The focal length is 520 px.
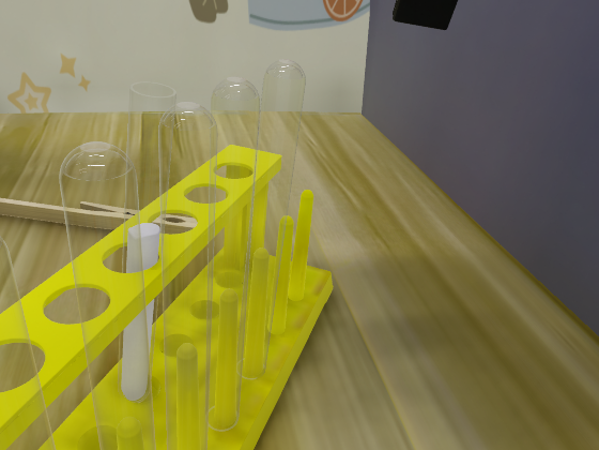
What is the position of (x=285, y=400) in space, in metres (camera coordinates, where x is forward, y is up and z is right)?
(0.261, -0.088, -0.007)

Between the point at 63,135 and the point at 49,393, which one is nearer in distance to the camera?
the point at 49,393

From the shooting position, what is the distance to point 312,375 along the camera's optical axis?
0.912 feet

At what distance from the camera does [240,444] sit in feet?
0.717

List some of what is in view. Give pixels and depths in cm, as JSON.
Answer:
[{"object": "empty test tube", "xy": [195, 180], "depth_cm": 13.2}]

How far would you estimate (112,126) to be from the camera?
0.570 m

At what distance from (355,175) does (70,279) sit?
363 mm

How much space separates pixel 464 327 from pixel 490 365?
0.107 feet

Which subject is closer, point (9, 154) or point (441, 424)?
point (441, 424)

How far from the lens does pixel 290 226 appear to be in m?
0.248

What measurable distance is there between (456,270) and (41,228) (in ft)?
1.003

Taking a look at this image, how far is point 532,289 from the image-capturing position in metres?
0.369

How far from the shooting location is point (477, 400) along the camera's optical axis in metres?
0.274

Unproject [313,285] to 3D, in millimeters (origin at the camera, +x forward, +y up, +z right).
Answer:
(322, -37, 9)

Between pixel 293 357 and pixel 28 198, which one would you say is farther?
pixel 28 198

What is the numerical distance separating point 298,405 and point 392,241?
183 millimetres

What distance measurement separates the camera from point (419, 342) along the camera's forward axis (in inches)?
12.18

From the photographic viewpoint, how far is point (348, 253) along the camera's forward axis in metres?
0.388
